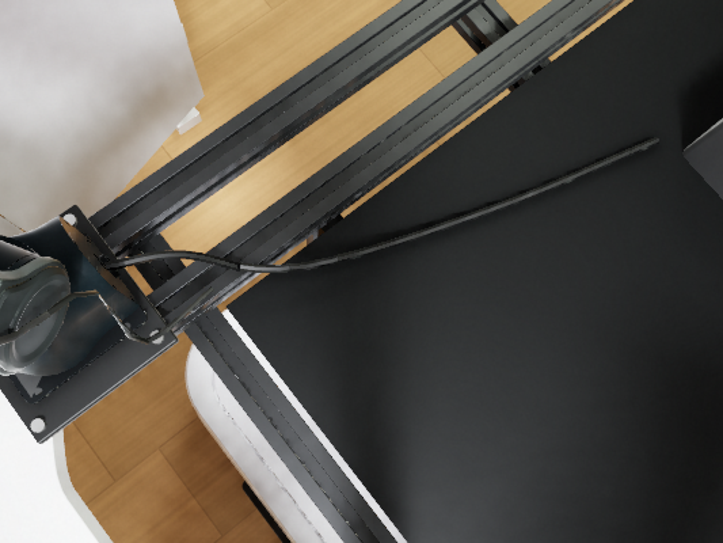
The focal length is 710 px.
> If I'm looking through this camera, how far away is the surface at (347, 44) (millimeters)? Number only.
549
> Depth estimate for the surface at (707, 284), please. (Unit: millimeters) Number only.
552
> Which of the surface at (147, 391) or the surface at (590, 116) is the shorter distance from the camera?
surface at (590, 116)
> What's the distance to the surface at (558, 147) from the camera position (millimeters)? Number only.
568
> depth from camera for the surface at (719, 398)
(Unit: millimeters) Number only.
533
